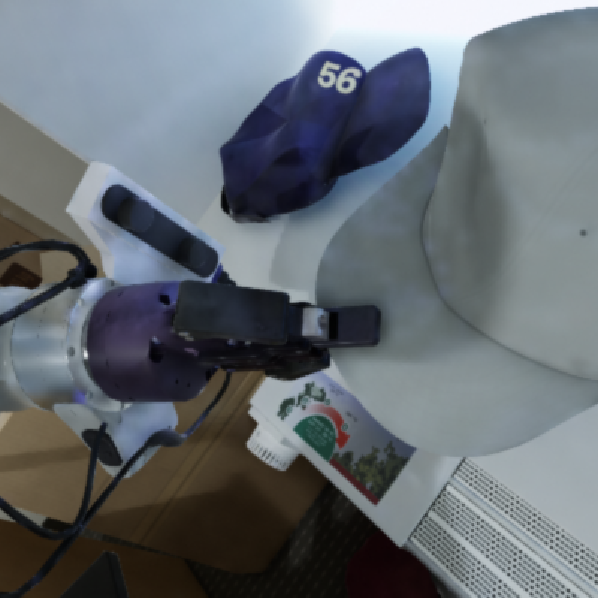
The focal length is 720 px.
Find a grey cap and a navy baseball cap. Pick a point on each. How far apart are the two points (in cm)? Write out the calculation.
Grey cap: pixel (510, 274), depth ≈ 33.3 cm
Navy baseball cap: pixel (298, 130), depth ≈ 74.2 cm
Gap across the image ≈ 19.2 cm
Depth gap = 74.2 − 33.3 = 40.9 cm
Distance = √(gap across the image² + depth gap²) = √(19.2² + 40.9²) = 45.2 cm
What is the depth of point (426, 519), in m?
0.711
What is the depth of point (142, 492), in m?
1.301
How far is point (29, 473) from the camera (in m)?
1.158
